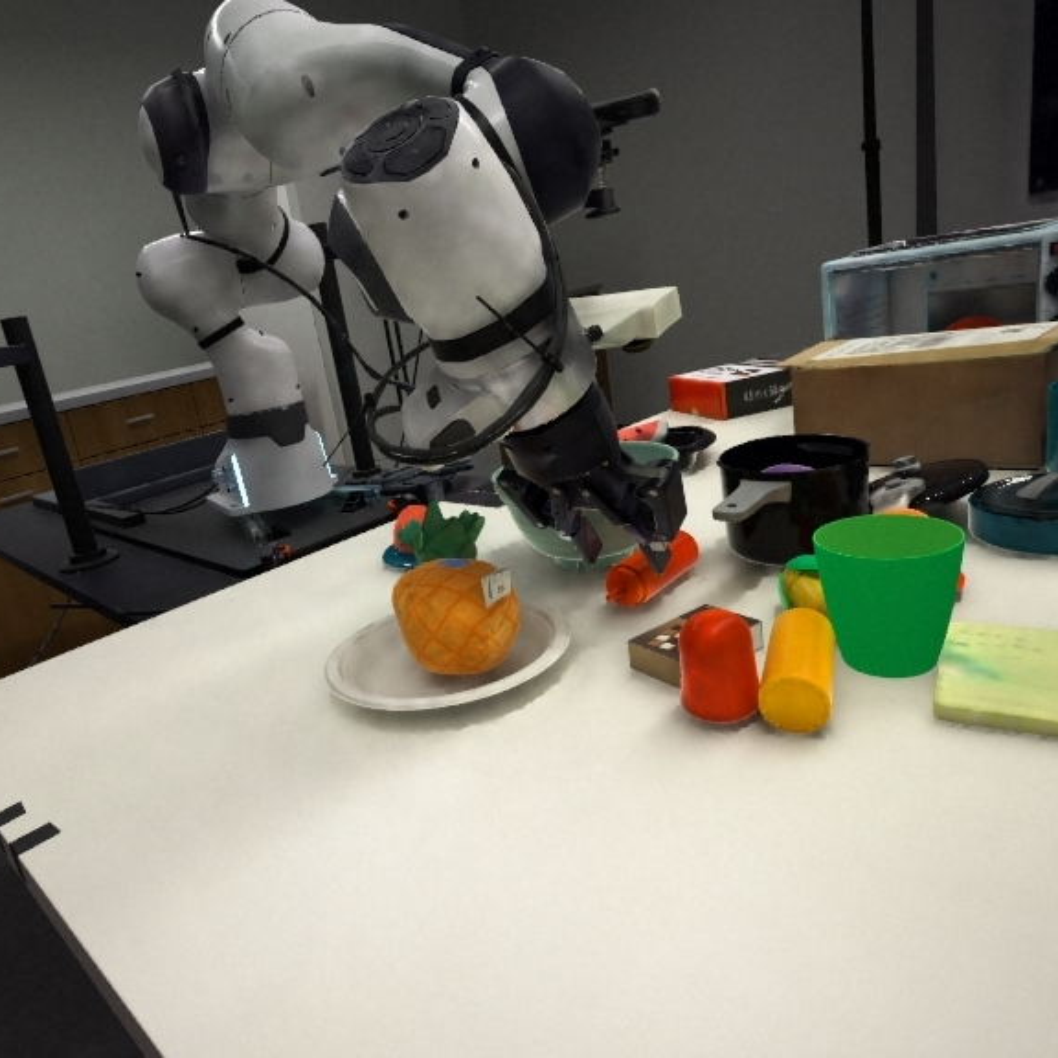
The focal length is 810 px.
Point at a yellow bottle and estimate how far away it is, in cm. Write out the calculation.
Position in the image: (809, 706)
Opposite edges: (764, 668), (833, 672)
Size in the image = sqrt((833 - 764)^2 + (672 - 668)^2) = 69 px
Physical size: about 3.7 cm
Distance from the camera = focal length * physical size / size in the image = 810 * 3.7 / 69 = 43.4 cm
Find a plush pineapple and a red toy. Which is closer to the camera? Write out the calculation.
Plush pineapple: pixel (450, 610), depth: about 52.1 cm
Red toy: pixel (726, 643), depth: about 43.6 cm
Depths: 43.6 < 52.1
Closer to the camera: red toy
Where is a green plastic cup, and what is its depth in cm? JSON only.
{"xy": [904, 601], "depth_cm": 44.1}
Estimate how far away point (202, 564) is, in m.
1.11
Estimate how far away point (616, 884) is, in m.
0.35
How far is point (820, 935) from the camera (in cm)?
30.9
